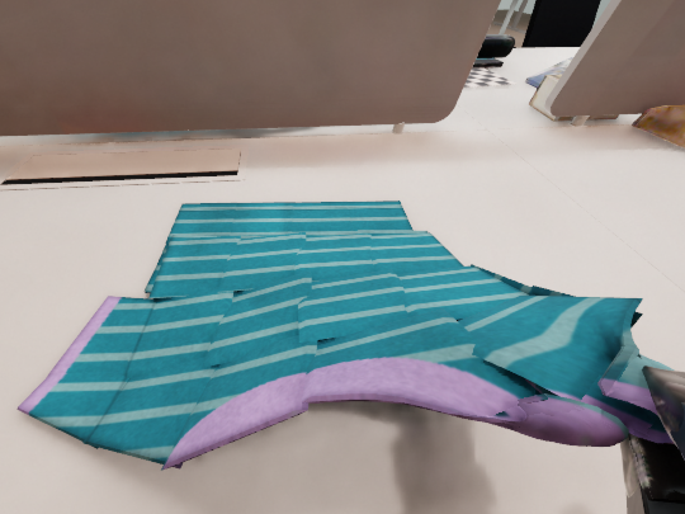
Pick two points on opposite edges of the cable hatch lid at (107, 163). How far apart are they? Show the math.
Real span ≈ 37.2 cm
Opposite edges: (19, 167), (239, 159)
Span in pixels = √((239 − 19)² + (167 − 159)²) = 220 px
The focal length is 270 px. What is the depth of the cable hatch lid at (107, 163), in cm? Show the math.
Distance = focal length × real span / span in pixels = 270 × 37.2 / 220 = 45.7 cm
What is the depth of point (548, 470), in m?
0.193
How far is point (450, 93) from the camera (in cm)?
49.8
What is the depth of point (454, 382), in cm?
12.0
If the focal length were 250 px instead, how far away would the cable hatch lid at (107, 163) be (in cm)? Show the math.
Distance = focal length × real span / span in pixels = 250 × 37.2 / 220 = 42.3 cm
